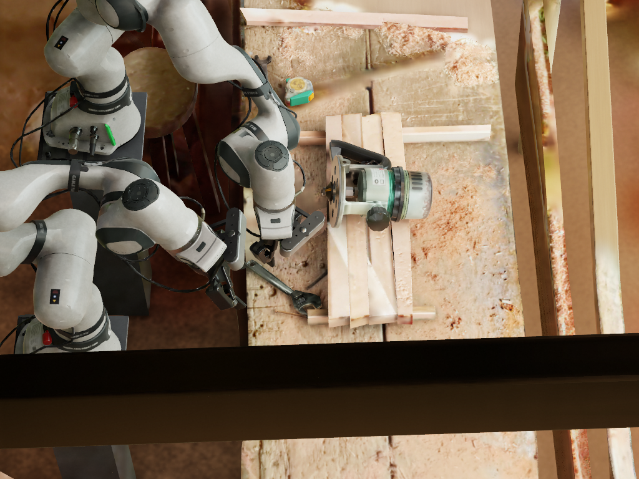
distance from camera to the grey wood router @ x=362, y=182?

~12.9 ft

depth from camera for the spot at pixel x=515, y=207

~16.2 ft

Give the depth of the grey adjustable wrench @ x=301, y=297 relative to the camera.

~13.0 ft

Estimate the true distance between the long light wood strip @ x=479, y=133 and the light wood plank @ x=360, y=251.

~1.4 ft

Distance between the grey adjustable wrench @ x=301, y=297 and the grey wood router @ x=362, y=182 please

~0.9 ft

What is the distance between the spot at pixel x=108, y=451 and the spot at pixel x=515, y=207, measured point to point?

~4.7 ft

